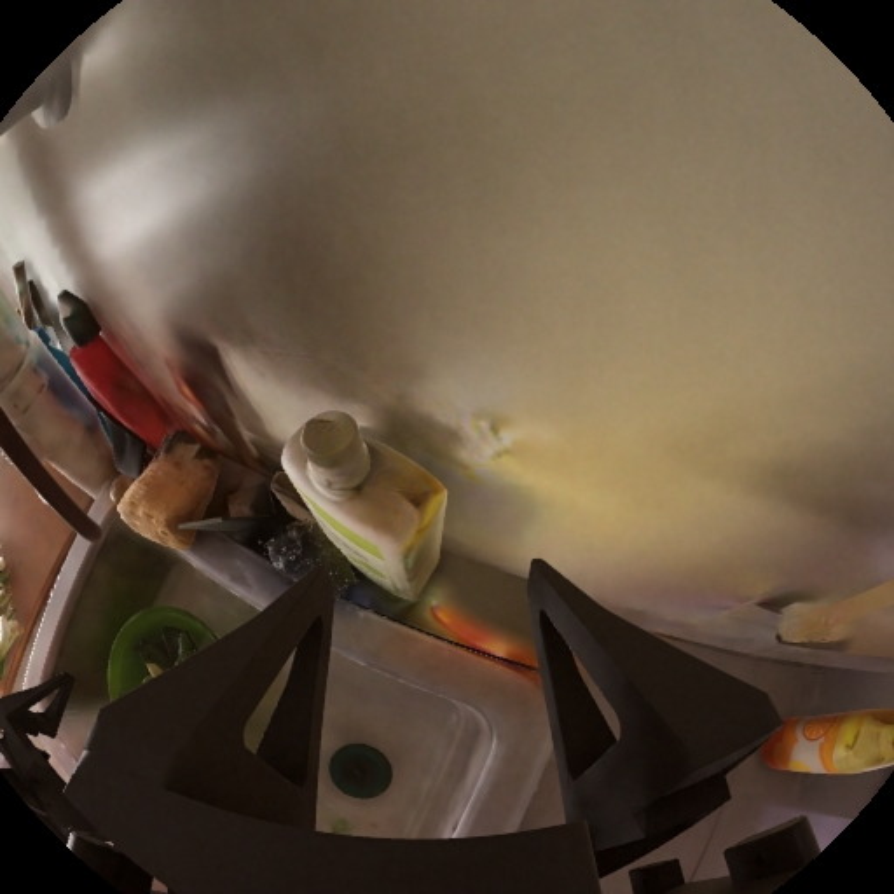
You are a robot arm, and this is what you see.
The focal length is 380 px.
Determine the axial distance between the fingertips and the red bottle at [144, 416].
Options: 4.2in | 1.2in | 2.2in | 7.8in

7.8in

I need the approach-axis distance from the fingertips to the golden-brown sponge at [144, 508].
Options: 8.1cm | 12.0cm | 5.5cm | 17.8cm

12.0cm

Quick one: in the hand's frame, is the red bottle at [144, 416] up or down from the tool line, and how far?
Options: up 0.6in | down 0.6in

down 0.6in

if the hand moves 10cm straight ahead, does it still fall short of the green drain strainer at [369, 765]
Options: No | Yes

No

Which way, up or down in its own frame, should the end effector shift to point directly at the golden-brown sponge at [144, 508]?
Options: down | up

down

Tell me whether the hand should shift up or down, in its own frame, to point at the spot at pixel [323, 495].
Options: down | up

down

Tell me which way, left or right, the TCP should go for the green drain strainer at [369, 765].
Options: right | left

left

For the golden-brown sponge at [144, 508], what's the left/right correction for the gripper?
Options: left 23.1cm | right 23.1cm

left 23.1cm

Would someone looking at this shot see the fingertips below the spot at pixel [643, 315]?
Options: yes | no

yes

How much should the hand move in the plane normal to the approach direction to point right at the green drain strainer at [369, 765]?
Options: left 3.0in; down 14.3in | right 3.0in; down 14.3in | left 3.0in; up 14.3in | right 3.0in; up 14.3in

left 3.0in; down 14.3in

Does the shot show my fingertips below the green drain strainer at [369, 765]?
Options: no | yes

no

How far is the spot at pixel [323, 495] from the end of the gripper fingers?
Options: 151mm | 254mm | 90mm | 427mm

90mm

